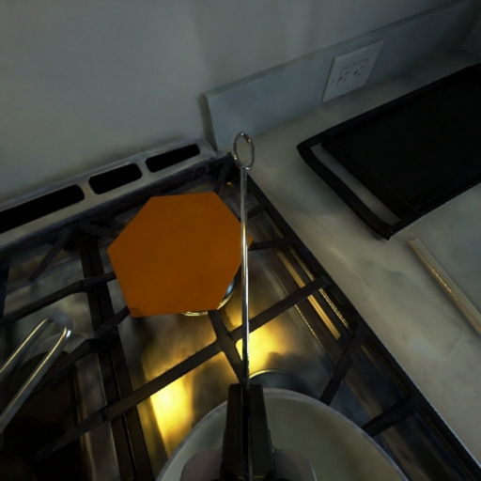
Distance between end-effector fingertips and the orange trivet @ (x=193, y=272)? Roughly 16.5 cm
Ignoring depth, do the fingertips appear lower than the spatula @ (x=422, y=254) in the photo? Yes
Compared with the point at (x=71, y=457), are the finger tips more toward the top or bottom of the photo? Top
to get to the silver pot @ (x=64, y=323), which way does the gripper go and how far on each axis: Left 10.8 cm, up 2.7 cm, forward 2.4 cm
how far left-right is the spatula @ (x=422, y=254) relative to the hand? Right 25.6 cm
